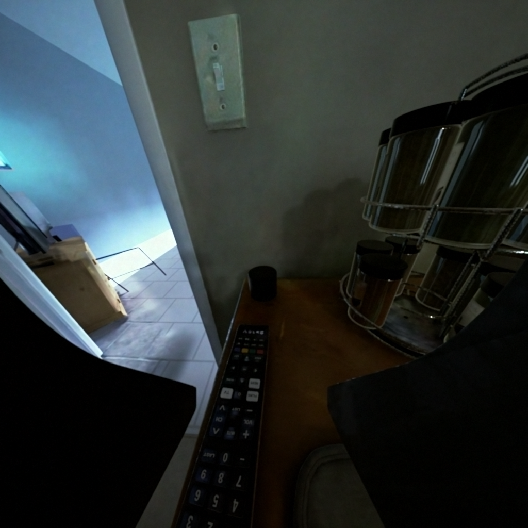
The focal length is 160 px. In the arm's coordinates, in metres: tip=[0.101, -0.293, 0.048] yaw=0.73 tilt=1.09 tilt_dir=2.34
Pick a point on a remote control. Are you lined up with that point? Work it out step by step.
Remote control: pixel (226, 461)
Spot straight below the gripper: (269, 455)
Gap right in the picture ≈ -0.029 m
Gap up in the picture ≈ -0.009 m
Picture right, in the arm's axes = (cos(yaw), sin(yaw)) = (cos(0.73), sin(0.73)) = (0.745, 0.667)
Picture up, in the arm's axes = (-sin(yaw), cos(yaw)) = (-0.667, 0.745)
Move = gap right * picture right + gap up * picture up = -0.029 * (0.745, 0.667) + (-0.009) * (-0.667, 0.745) = (-0.016, -0.026) m
New position = tip + move = (0.101, -0.293) + (-0.016, -0.026) = (0.085, -0.319) m
Distance to move = sqrt((-0.016)^2 + (-0.026)^2) = 0.031 m
Lined up (within 0.02 m)? 0.031 >= 0.02, so no
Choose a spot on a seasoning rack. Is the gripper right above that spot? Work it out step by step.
Seasoning rack: pixel (413, 329)
Spot straight below the gripper: (269, 455)
Gap right in the picture ≈ 0.195 m
Gap up in the picture ≈ 0.104 m
Picture right, in the arm's axes = (cos(yaw), sin(yaw)) = (cos(0.73), sin(0.73)) = (0.745, 0.667)
Picture up, in the arm's axes = (-sin(yaw), cos(yaw)) = (-0.667, 0.745)
Move = gap right * picture right + gap up * picture up = 0.195 * (0.745, 0.667) + 0.104 * (-0.667, 0.745) = (0.076, 0.208) m
New position = tip + move = (0.101, -0.293) + (0.076, 0.208) = (0.177, -0.085) m
Distance to move = sqrt(0.076^2 + 0.208^2) = 0.221 m
Lined up (within 0.02 m)? 0.221 >= 0.02, so no
